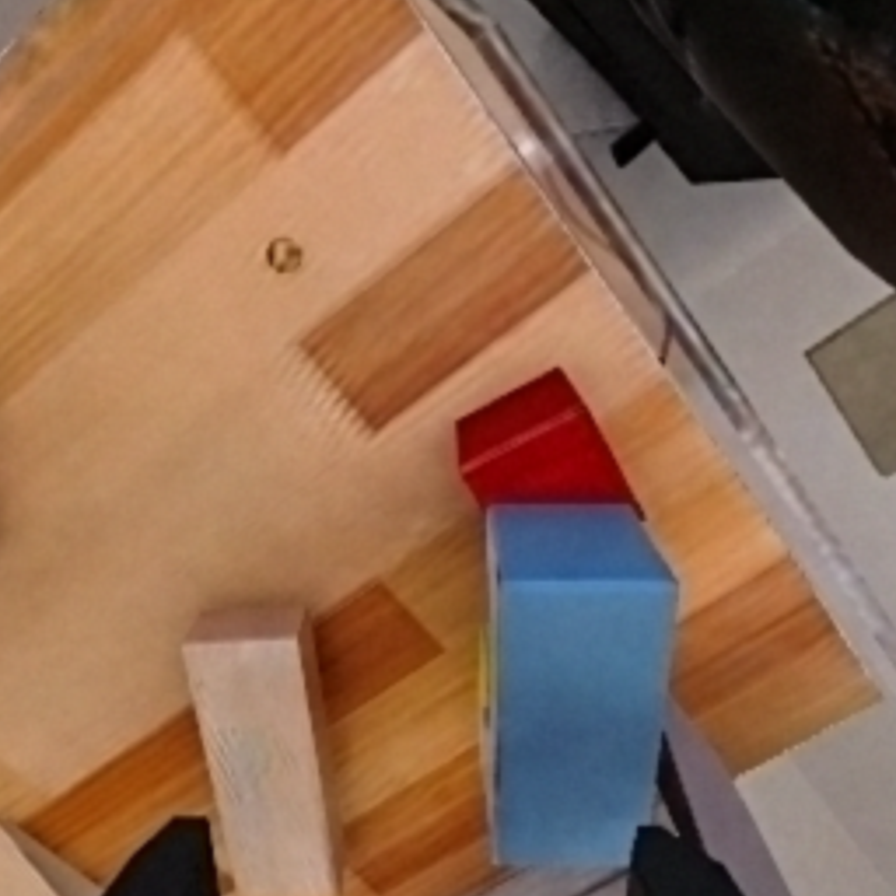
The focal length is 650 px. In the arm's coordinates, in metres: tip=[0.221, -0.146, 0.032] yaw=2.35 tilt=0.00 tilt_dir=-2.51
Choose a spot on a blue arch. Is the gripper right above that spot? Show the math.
Blue arch: at (589, 719)
Where the gripper would land: (434, 555)
Offset right in the picture: about 0.027 m
Offset up in the picture: about 0.004 m
Picture right, in the arm's axes = (cos(yaw), sin(yaw)) = (cos(2.35), sin(2.35)) = (-0.703, 0.711)
Picture up, in the arm's axes = (-sin(yaw), cos(yaw)) = (-0.711, -0.703)
Move = offset right * picture right + offset up * picture up = 0.027 * (-0.703, 0.711) + 0.004 * (-0.711, -0.703) = (-0.022, 0.016) m
New position = tip + move = (0.221, -0.146) + (-0.022, 0.016) = (0.199, -0.130) m
Distance to move = sqrt((-0.022)^2 + 0.016^2) = 0.027 m
Lined up (within 0.02 m)? 0.027 >= 0.02, so no
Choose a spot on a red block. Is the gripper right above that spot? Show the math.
Red block: at (540, 446)
Where the gripper would land: (434, 555)
Offset right in the picture: about 0.021 m
Offset up in the picture: about 0.043 m
Picture right, in the arm's axes = (cos(yaw), sin(yaw)) = (cos(2.35), sin(2.35)) = (-0.703, 0.711)
Picture up, in the arm's axes = (-sin(yaw), cos(yaw)) = (-0.711, -0.703)
Move = offset right * picture right + offset up * picture up = 0.021 * (-0.703, 0.711) + 0.043 * (-0.711, -0.703) = (-0.045, -0.015) m
New position = tip + move = (0.221, -0.146) + (-0.045, -0.015) = (0.176, -0.161) m
Distance to move = sqrt((-0.045)^2 + (-0.015)^2) = 0.047 m
Lined up (within 0.02 m)? 0.047 >= 0.02, so no
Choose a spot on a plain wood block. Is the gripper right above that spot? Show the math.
Plain wood block: at (278, 845)
Where the gripper would land: (434, 555)
Offset right in the picture: about -0.043 m
Offset up in the picture: about -0.081 m
Picture right, in the arm's axes = (cos(yaw), sin(yaw)) = (cos(2.35), sin(2.35)) = (-0.703, 0.711)
Picture up, in the arm's axes = (-sin(yaw), cos(yaw)) = (-0.711, -0.703)
Move = offset right * picture right + offset up * picture up = -0.043 * (-0.703, 0.711) + (-0.081) * (-0.711, -0.703) = (0.088, 0.026) m
New position = tip + move = (0.221, -0.146) + (0.088, 0.026) = (0.309, -0.120) m
Distance to move = sqrt(0.088^2 + 0.026^2) = 0.092 m
Lined up (within 0.02 m)? 0.092 >= 0.02, so no
